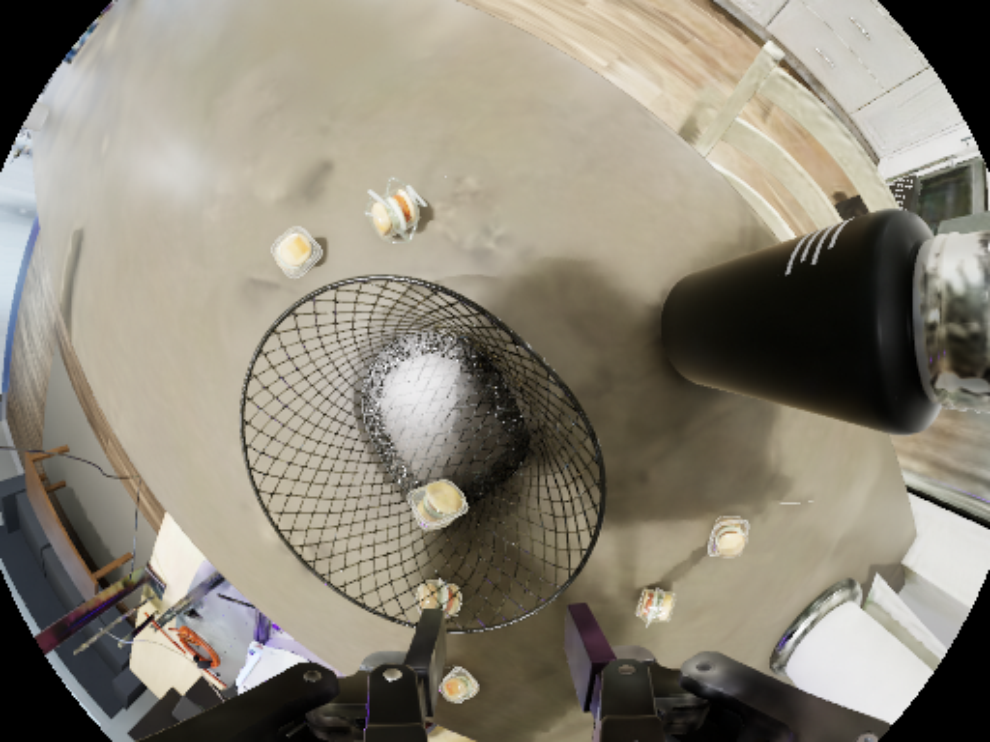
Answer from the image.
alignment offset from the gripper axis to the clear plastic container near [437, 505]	42 mm to the left; 17 mm up
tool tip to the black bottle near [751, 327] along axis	20 mm
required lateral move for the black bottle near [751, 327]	right
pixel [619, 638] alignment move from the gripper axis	120 mm to the right; 152 mm down
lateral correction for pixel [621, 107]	right
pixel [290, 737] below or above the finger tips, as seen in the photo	below
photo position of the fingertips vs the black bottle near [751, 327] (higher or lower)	lower
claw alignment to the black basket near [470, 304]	14 mm to the left; 124 mm up
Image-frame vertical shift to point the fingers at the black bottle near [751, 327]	up
